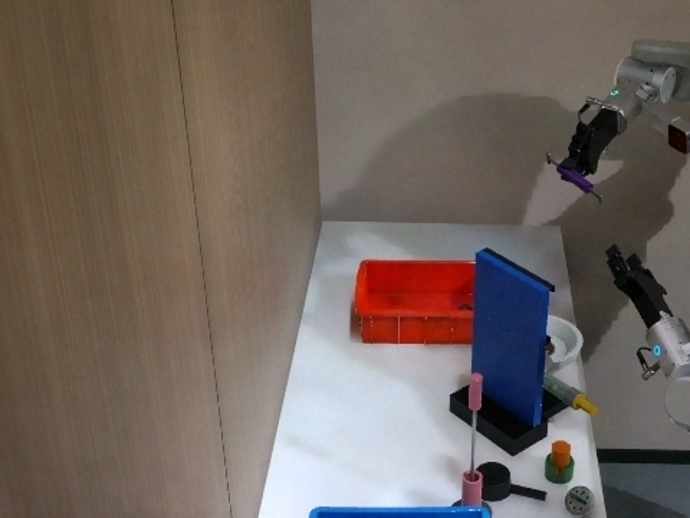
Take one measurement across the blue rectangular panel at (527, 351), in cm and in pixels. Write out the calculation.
Actual size ≈ 17.2 cm
Edges: (471, 351), (579, 351)
Size in pixels = 579 − 471 = 108 px
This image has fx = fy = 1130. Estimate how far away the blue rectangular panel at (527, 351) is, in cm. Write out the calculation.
Depth = focal length × actual size / size in pixels = 1130 × 17.2 / 108 = 180.0 cm
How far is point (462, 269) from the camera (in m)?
2.095
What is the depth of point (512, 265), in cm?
167.6
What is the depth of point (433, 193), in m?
2.334
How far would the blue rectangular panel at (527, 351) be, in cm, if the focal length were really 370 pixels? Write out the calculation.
Depth = focal length × actual size / size in pixels = 370 × 17.2 / 108 = 58.9 cm
